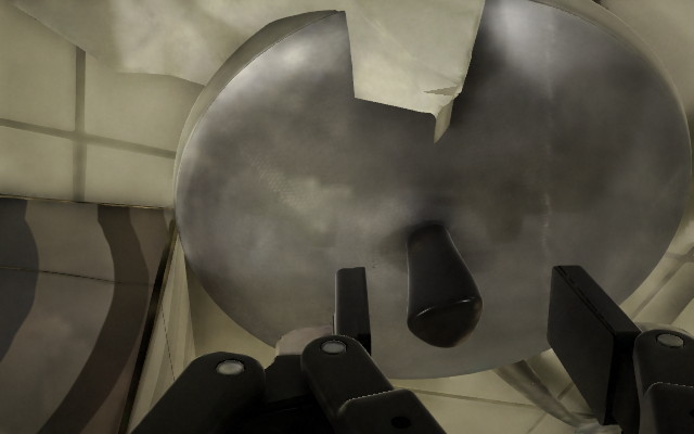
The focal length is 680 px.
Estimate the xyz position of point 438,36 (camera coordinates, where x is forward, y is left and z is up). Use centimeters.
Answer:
(15.3, -2.1, 4.1)

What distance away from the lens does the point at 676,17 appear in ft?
0.622

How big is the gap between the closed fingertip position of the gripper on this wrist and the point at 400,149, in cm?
4.2

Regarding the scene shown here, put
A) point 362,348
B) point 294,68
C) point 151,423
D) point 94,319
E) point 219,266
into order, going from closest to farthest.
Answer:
point 151,423 → point 362,348 → point 294,68 → point 94,319 → point 219,266

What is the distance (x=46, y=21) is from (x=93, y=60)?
17mm

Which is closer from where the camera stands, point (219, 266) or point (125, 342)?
point (125, 342)

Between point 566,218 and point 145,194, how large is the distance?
0.136 meters

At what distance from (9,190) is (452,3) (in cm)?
15.9

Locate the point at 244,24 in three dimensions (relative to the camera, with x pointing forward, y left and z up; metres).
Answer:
(0.174, 0.026, 0.049)

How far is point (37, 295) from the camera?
0.194 m

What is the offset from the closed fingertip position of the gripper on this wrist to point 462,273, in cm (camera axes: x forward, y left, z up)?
(0.8, -0.3, 0.5)

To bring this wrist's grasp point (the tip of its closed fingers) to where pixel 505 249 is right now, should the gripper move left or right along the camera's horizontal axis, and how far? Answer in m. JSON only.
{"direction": "right", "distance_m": 0.021}

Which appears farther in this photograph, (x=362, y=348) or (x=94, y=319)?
(x=94, y=319)

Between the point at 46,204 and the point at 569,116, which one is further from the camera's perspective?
the point at 46,204

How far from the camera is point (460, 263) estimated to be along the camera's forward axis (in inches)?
7.30

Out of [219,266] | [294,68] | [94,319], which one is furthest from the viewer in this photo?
[219,266]

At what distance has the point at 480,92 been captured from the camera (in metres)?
0.172

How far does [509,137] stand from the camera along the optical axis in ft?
0.592

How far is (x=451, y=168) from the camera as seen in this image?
0.186m

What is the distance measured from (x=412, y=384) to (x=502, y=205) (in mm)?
142

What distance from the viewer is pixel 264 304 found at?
0.735 feet

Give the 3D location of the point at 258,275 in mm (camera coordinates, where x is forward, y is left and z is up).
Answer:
(214, 28, -18)

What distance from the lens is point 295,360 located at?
0.131 metres

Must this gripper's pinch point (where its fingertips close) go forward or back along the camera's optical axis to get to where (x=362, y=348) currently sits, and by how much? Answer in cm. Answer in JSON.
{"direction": "back", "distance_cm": 4.9}

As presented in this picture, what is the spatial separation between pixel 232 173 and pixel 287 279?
0.043 meters

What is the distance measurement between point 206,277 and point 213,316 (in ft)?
0.195

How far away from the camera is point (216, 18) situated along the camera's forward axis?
0.175 meters
